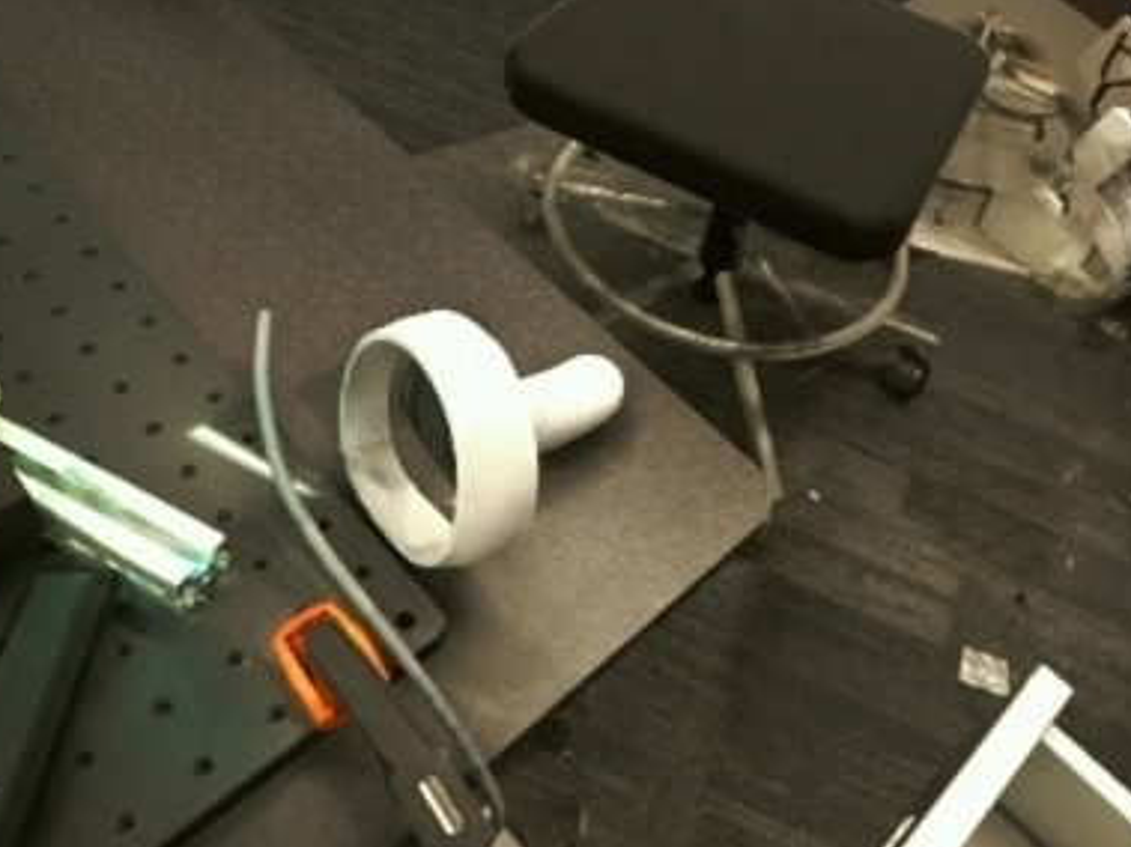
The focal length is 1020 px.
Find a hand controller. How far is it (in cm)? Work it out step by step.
Pixel: (478, 445)
Opposite edges: (427, 566), (496, 343)
Size in pixels = sqrt((496 - 427)^2 + (566 - 343)^2) = 233 px
Actual size ≈ 8.3 cm
Distance = focal length * actual size / size in pixels = 1020 * 8.3 / 233 = 36.3 cm
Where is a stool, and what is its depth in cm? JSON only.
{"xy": [646, 67], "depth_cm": 107.0}
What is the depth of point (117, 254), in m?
0.45
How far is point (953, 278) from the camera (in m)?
1.76
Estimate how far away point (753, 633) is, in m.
1.24
